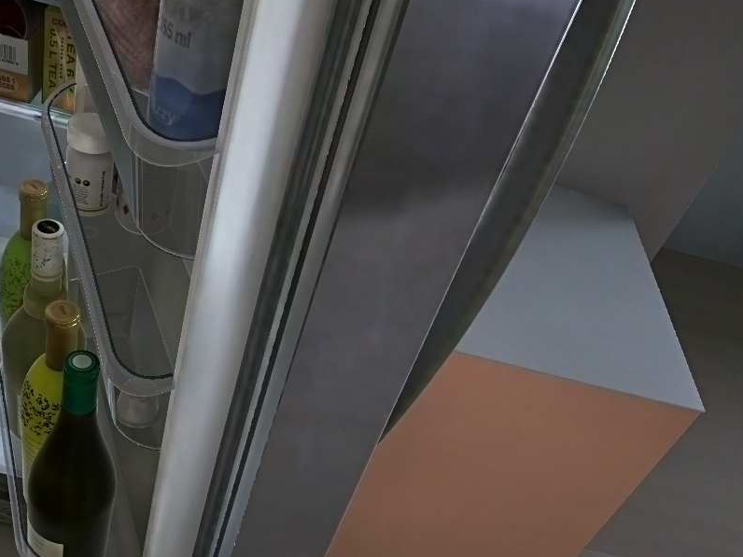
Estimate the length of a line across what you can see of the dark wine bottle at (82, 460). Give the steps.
Real span ≈ 6.7 cm
Opposite edges: (37, 453), (114, 466)
Span in the image = √((114 − 37)² + (466 − 453)²) = 78 px
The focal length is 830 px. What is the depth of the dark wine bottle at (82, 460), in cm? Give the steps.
Depth = focal length × real span / span in the image = 830 × 6.7 / 78 = 71.3 cm
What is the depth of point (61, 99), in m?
1.182
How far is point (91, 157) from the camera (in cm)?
76.5
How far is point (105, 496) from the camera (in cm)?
72.0
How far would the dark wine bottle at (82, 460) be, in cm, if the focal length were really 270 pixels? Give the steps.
Depth = focal length × real span / span in the image = 270 × 6.7 / 78 = 23.2 cm
